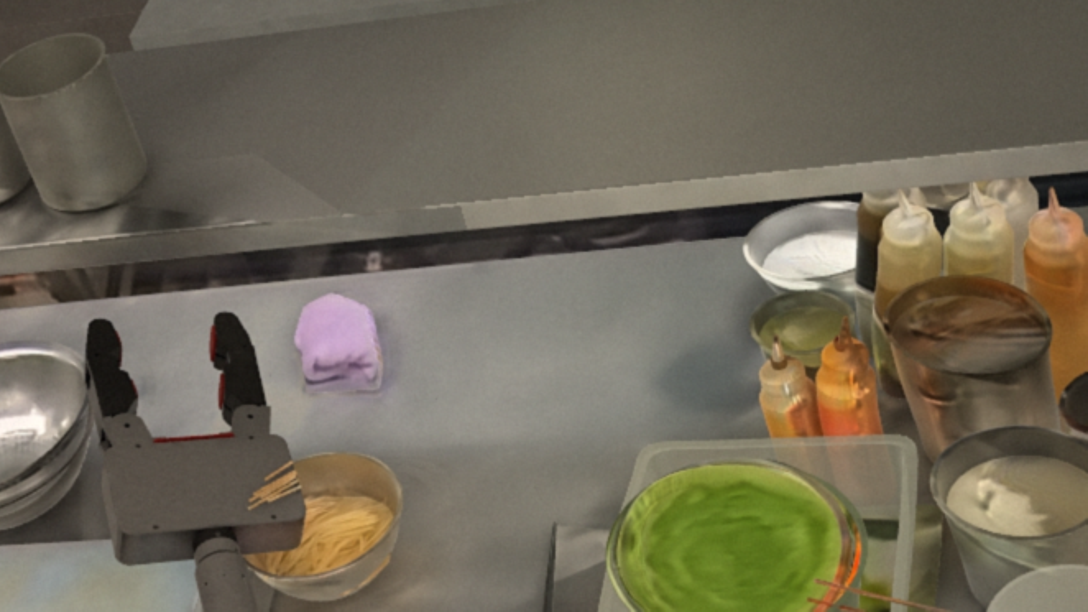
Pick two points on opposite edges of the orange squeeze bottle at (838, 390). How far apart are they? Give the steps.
Real size ≈ 5.2 cm
Opposite edges: (817, 393), (875, 386)
Apparent size = √((875 − 817)² + (393 − 386)²) = 58 px
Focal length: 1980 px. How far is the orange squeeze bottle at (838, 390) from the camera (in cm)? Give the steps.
Distance from the camera = focal length × real size ÷ apparent size = 1980 × 5.2 ÷ 58 = 177.5 cm
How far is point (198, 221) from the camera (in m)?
1.630
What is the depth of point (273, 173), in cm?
166.2
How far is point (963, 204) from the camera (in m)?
1.855
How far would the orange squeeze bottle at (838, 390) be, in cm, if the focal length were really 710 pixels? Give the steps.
Distance from the camera = focal length × real size ÷ apparent size = 710 × 5.2 ÷ 58 = 63.7 cm
